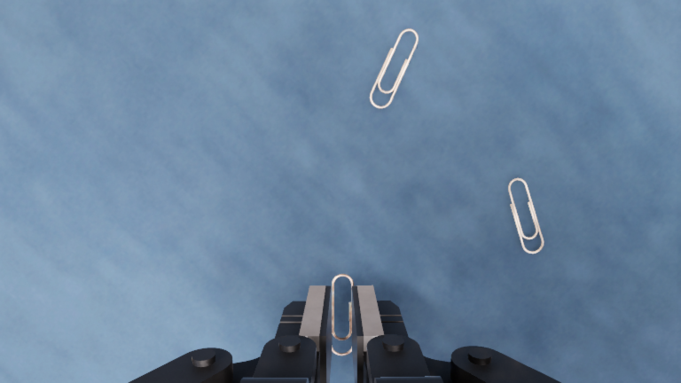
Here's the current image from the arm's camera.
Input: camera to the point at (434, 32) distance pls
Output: 0.162 meters
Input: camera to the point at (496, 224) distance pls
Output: 0.174 meters
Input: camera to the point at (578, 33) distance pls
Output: 0.162 meters
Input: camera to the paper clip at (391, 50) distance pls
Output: 0.161 meters
